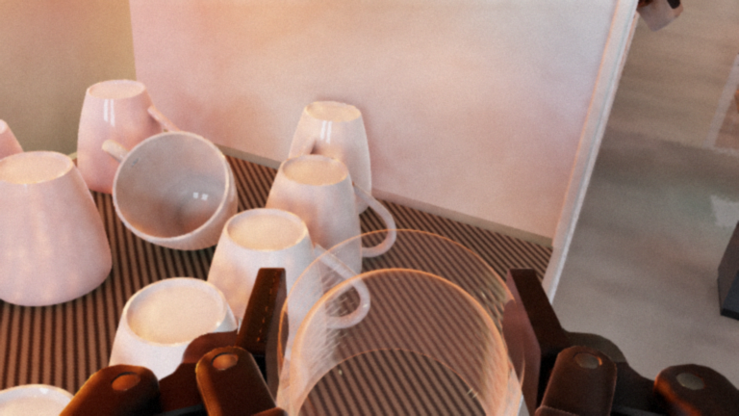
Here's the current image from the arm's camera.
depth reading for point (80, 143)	55.0 cm
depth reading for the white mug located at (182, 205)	49.8 cm
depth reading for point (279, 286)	16.2 cm
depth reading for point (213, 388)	12.3 cm
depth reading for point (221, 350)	13.4 cm
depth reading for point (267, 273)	16.8 cm
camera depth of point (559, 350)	14.0 cm
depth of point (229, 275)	36.2 cm
